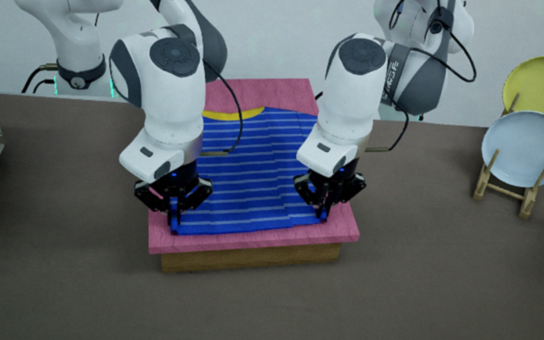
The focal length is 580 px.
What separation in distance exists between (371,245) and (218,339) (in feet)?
1.237

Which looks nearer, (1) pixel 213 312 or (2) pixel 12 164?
(1) pixel 213 312

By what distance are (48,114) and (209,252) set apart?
1.950ft

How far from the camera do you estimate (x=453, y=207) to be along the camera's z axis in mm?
1298

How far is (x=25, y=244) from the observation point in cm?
111.2

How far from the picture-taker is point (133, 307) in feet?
3.409

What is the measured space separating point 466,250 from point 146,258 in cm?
65.5

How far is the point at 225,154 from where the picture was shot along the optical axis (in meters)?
0.930

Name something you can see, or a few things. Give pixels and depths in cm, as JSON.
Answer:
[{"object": "pink board", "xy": [329, 244], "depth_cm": 111.4}, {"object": "wooden plate rack", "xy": [529, 203], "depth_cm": 126.8}]

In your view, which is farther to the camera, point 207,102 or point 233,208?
point 207,102

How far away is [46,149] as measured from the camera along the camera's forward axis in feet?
4.260

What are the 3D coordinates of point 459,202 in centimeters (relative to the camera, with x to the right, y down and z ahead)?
(42.4, 7.4, 130.9)

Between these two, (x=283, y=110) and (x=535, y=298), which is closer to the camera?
(x=535, y=298)

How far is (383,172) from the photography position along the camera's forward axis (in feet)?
4.450

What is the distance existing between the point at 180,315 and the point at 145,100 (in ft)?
1.378

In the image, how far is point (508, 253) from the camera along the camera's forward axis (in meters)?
1.218

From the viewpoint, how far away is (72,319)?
1.011m

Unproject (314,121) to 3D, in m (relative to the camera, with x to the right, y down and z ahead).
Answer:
(0.094, -0.107, 1.284)
